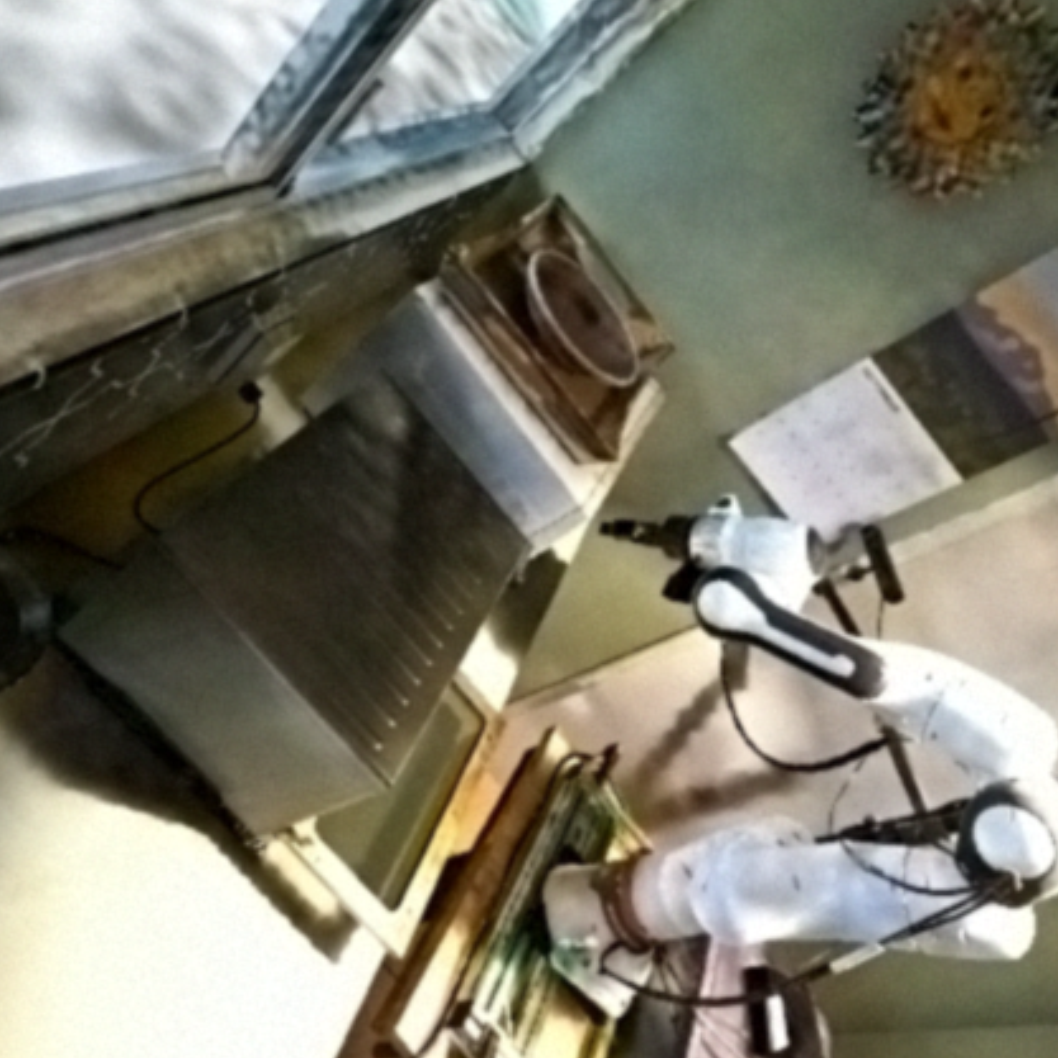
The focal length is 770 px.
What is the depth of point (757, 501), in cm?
162.8
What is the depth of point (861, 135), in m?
1.260
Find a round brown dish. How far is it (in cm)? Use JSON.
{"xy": [569, 305], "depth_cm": 128.1}
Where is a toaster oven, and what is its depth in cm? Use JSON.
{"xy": [391, 564], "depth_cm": 81.0}
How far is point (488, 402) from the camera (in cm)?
104.4
